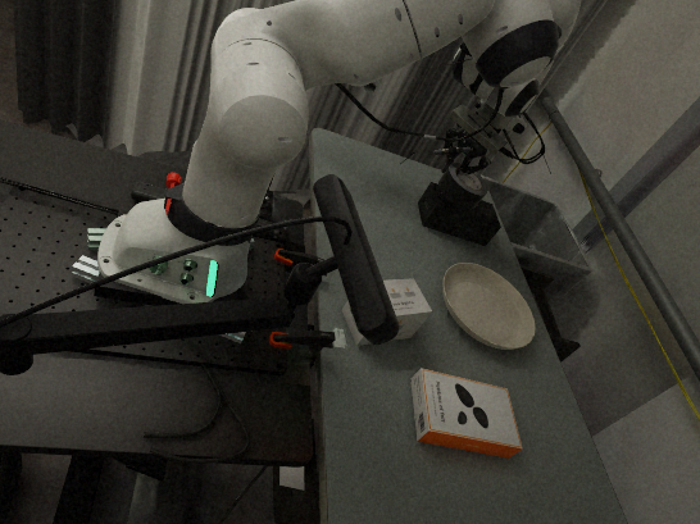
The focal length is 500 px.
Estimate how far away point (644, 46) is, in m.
1.685
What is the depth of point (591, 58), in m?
1.942
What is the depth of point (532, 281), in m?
1.494
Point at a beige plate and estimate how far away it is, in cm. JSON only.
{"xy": [491, 297], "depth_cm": 121.4}
